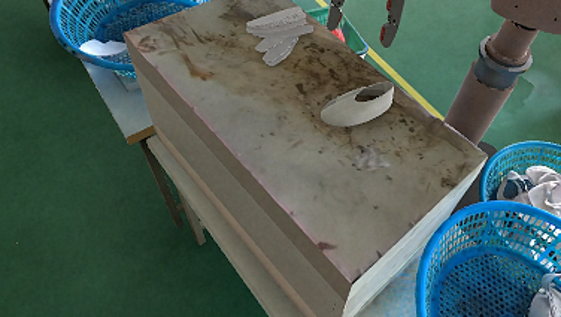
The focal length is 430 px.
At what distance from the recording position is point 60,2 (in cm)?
135.7

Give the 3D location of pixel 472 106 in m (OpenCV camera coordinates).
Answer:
(0.647, -0.173, 1.358)

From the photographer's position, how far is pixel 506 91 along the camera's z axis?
126.8 cm

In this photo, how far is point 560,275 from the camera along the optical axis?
40.52 inches

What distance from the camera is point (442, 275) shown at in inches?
41.96

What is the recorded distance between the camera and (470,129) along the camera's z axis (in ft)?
4.703

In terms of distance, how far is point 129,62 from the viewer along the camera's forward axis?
1.405 m

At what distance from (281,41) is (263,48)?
4.8cm

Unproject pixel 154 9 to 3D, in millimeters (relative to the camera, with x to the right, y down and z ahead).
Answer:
(-434, -524, 1548)

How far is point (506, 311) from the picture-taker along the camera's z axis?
101.3 centimetres

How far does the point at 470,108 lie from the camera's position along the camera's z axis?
4.482 feet

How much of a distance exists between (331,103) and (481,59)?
667 mm

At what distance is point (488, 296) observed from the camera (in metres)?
1.033

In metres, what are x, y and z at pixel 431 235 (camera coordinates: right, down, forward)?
(0.366, 0.185, 0.995)
